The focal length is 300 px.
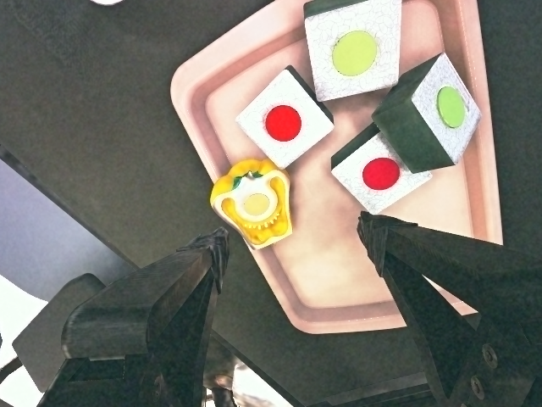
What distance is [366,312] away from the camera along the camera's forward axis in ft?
0.759

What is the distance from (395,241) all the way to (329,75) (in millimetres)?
78

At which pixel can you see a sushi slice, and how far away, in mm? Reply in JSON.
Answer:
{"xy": [421, 107], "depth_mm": 123}

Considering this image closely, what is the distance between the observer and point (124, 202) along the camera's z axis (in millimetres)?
224

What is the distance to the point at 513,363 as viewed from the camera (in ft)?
0.204

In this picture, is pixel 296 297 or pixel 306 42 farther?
pixel 296 297

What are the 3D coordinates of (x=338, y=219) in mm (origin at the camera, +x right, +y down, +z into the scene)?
(44, 10, 198)

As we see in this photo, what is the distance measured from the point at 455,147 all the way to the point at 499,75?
2.08 inches

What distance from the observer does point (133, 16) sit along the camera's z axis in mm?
160

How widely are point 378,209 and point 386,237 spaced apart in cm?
5.6

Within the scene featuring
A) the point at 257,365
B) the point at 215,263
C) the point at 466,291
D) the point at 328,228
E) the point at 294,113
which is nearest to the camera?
the point at 466,291

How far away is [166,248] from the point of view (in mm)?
241

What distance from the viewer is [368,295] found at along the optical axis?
22.9 cm

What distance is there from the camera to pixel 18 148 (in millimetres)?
214

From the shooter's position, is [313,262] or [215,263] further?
[313,262]

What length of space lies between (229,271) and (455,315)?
170 millimetres

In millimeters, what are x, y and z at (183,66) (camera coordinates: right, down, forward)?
(-46, -72, 158)

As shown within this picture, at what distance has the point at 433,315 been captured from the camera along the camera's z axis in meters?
0.103
